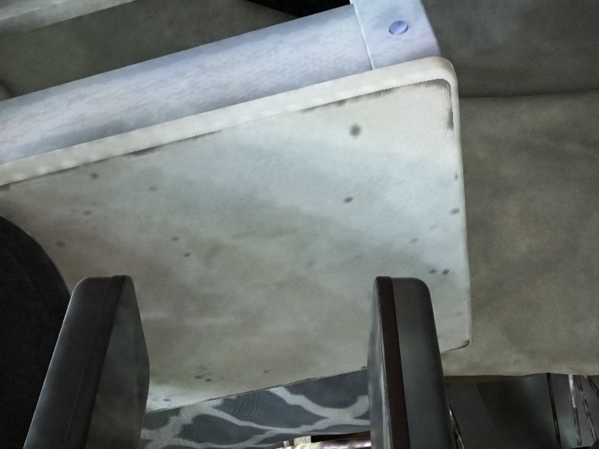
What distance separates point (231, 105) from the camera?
312mm

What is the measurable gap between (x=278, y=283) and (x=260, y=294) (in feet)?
0.050

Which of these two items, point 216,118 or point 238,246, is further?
point 238,246

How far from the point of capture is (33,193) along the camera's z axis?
1.073 feet

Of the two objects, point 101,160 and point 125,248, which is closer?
point 101,160

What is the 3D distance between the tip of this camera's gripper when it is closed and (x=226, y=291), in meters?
0.326

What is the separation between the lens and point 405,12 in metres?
0.327

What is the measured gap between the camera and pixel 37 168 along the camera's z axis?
31.7 centimetres

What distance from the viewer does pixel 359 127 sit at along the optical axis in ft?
1.036

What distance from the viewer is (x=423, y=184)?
0.354 m

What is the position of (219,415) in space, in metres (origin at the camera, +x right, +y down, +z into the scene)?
(-0.086, 0.204, 0.765)

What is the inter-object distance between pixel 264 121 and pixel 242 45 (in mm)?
59

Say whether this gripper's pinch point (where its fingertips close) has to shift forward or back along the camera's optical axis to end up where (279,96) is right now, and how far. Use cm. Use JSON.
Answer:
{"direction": "forward", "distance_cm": 21.5}

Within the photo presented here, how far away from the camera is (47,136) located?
33.9cm

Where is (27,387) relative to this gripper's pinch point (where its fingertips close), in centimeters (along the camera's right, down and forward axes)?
(-9.4, 4.7, 16.8)

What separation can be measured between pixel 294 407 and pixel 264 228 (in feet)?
1.334

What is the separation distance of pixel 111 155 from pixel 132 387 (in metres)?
0.239

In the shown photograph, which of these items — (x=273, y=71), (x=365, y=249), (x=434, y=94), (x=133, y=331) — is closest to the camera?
(x=133, y=331)

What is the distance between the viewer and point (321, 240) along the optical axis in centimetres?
38.4

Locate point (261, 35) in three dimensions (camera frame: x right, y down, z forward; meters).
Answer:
(-0.018, -0.092, 0.347)

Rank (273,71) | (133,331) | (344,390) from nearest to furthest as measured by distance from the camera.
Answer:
(133,331) < (273,71) < (344,390)

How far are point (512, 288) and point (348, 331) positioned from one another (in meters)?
0.304

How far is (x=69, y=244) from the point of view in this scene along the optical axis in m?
0.361

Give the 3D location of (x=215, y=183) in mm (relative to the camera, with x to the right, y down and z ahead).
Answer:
(-39, -19, 336)

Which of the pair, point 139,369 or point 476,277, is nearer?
point 139,369

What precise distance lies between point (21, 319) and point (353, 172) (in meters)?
0.160

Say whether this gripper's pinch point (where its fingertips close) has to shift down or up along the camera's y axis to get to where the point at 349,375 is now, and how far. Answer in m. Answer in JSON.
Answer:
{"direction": "down", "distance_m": 0.134}
